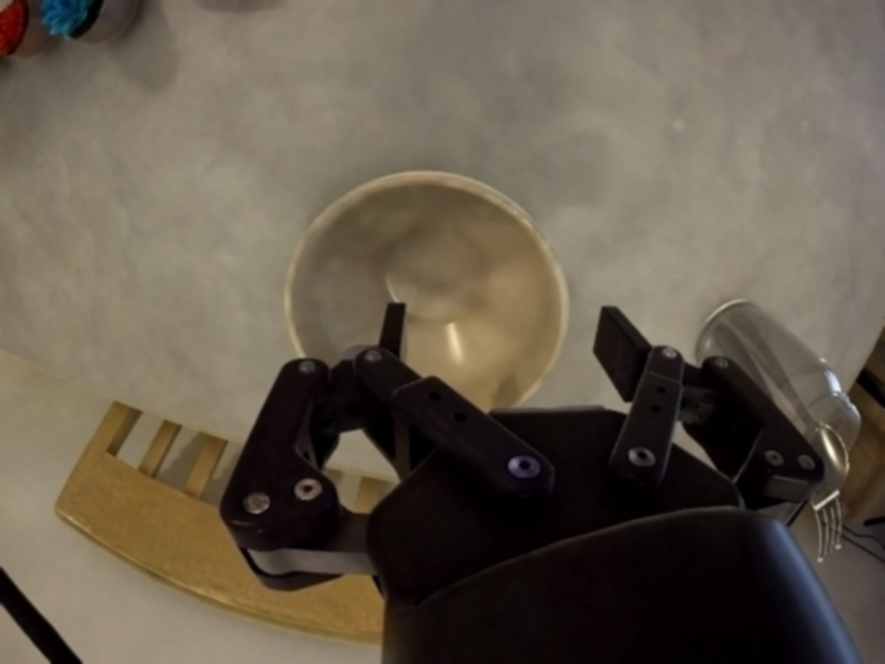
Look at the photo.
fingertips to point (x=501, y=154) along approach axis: 4.1 in
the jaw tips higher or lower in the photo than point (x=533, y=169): Lower
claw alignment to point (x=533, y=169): Right by 1.3 in, then up by 2.0 in
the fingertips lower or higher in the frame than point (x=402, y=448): Higher
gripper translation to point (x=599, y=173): Right by 3.0 in, then up by 2.0 in, then forward by 4.0 in
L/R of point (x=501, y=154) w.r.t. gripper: Right
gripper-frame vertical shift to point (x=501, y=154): Up by 2.3 in
